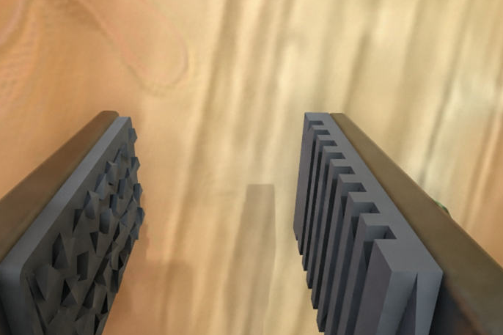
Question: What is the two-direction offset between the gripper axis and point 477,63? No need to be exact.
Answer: Right 7cm, up 1cm.

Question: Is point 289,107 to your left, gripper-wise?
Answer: No.

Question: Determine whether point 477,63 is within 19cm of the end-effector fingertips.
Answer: Yes.

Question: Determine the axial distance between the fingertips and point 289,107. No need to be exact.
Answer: 4cm.

